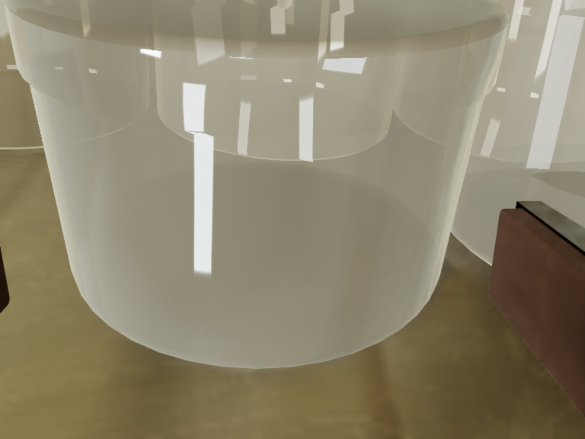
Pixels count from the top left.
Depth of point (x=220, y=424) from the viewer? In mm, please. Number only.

108

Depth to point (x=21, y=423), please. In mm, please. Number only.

106

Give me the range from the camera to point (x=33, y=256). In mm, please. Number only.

144

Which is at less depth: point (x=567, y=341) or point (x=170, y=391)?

point (x=567, y=341)

